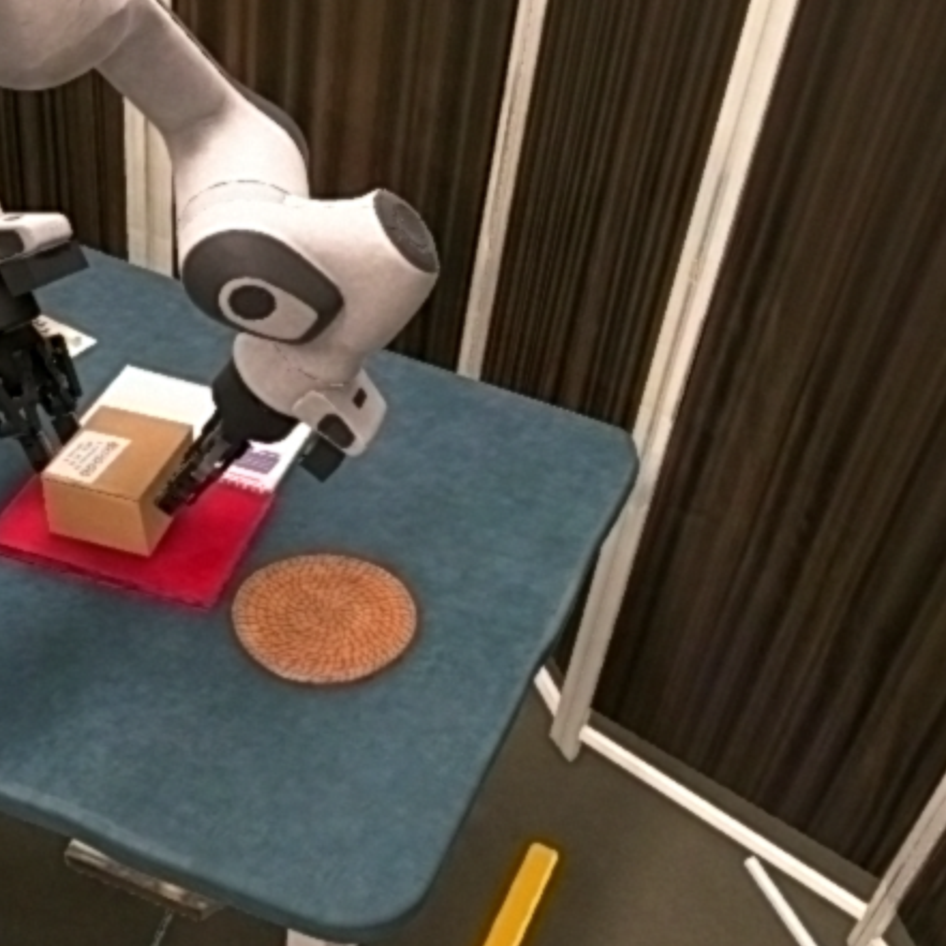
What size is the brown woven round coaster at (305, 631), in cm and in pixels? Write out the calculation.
Physical size ≈ 15.8 cm
Opposite edges: (232, 619), (416, 619)
Apparent size = 416 - 232 = 184 px
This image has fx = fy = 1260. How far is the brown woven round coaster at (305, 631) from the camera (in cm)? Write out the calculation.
Distance = focal length * physical size / apparent size = 1260 * 15.8 / 184 = 108.2 cm
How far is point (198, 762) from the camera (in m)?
0.963
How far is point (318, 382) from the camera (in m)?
0.961
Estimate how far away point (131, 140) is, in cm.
167.1
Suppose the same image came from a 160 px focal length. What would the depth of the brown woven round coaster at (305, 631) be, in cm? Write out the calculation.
Distance = focal length * physical size / apparent size = 160 * 15.8 / 184 = 13.7 cm
